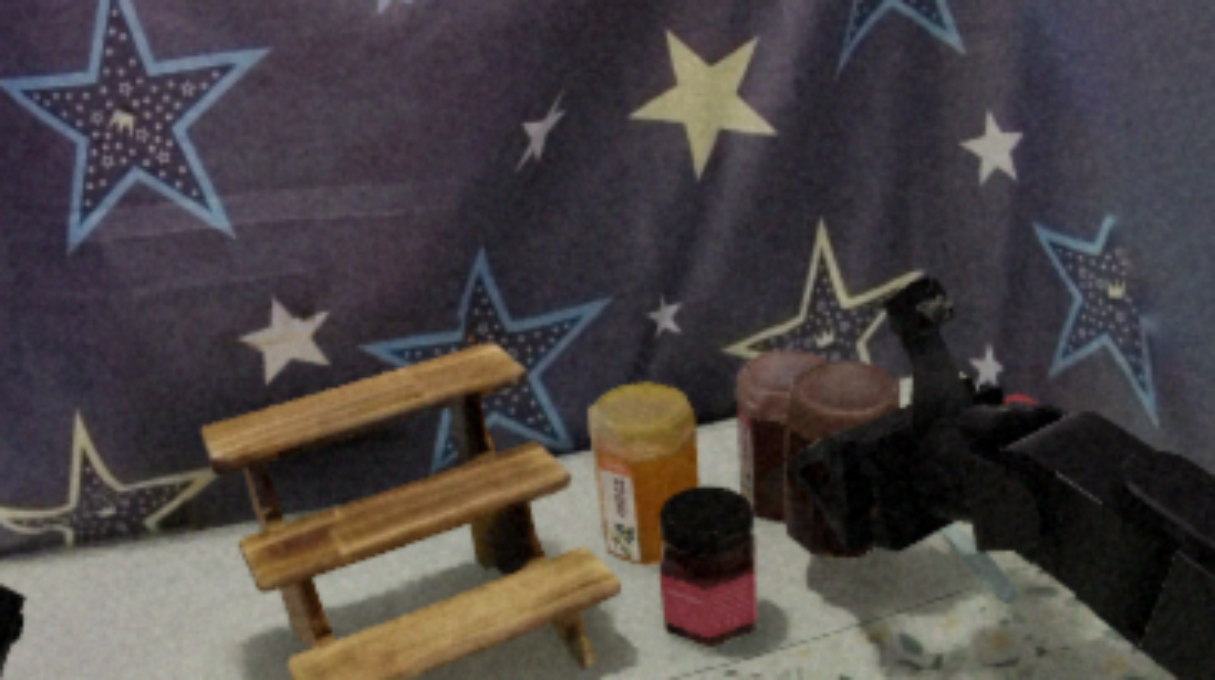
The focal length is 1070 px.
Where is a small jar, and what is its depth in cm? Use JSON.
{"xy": [688, 595], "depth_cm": 61.3}
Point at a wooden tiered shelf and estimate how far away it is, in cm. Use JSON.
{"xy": [383, 661], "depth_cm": 54.2}
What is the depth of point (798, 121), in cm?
82.3
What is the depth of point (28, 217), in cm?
63.4
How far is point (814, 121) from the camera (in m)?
0.83
